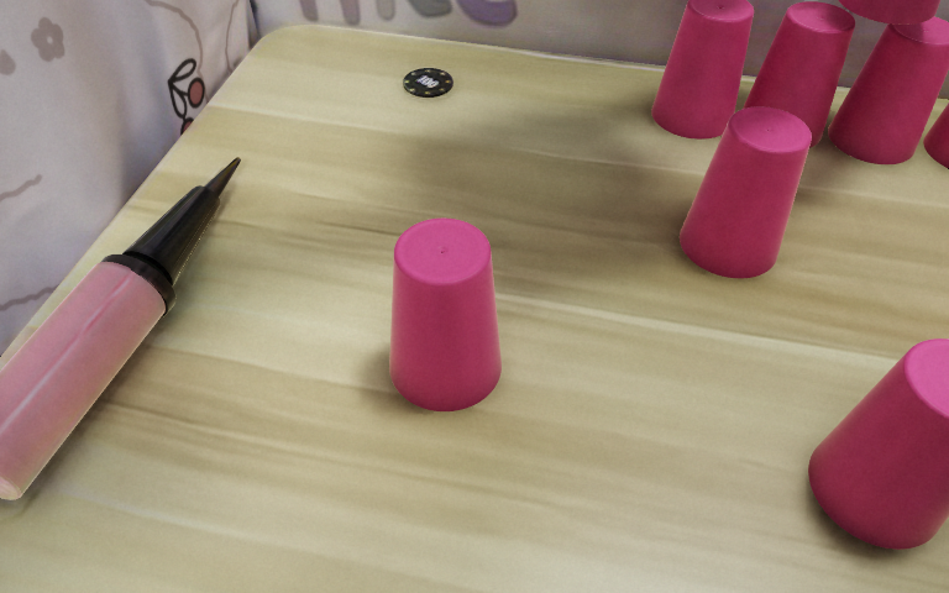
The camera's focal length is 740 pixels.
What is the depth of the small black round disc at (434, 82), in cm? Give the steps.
Actual span ≈ 3.9 cm
Edge pixels: (402, 82), (453, 82)
Apparent span = 453 - 402 = 51 px
Distance = focal length * actual span / apparent span = 740 * 3.9 / 51 = 56.6 cm
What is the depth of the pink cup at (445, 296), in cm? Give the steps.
Actual span ≈ 9.7 cm
Edge pixels: (445, 217), (445, 411)
Apparent span = 411 - 217 = 194 px
Distance = focal length * actual span / apparent span = 740 * 9.7 / 194 = 37.0 cm
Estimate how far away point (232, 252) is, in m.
0.447
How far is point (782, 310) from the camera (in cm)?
42.0
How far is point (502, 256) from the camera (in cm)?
44.7
